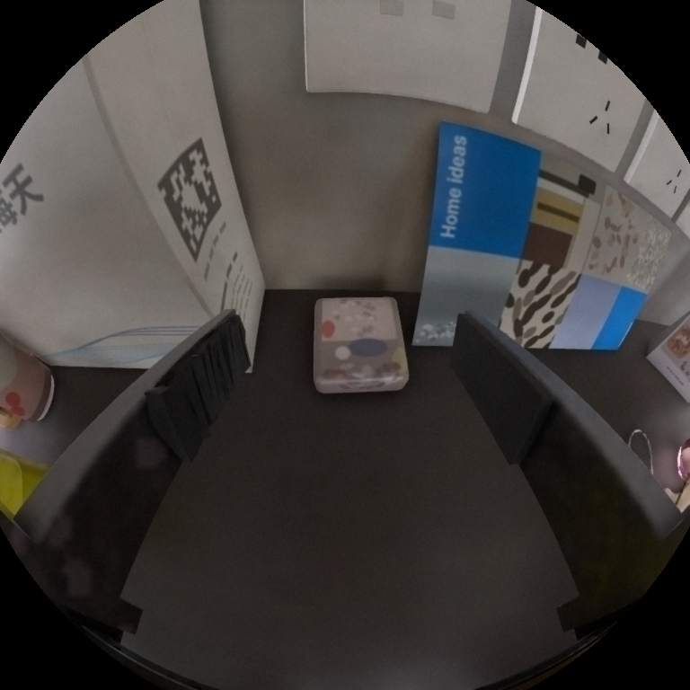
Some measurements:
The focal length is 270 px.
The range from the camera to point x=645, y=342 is 18.4 centimetres.
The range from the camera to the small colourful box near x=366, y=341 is 15.6 centimetres.
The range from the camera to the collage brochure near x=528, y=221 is 11.7 centimetres.
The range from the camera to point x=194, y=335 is 6.3 centimetres.
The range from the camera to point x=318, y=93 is 8.3 centimetres.
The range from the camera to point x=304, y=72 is 7.3 centimetres.
